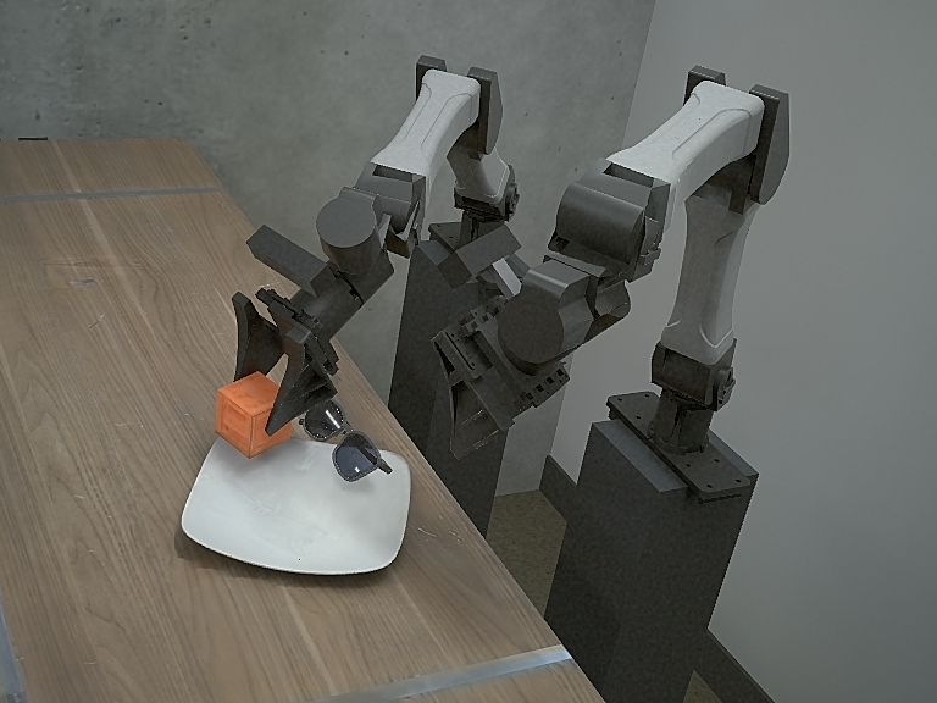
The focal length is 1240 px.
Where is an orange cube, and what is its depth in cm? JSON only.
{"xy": [247, 415], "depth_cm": 121.0}
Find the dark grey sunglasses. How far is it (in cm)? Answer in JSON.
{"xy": [362, 457], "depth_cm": 125.6}
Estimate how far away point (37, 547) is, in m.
1.124
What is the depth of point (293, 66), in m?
2.090
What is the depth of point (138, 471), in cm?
124.4
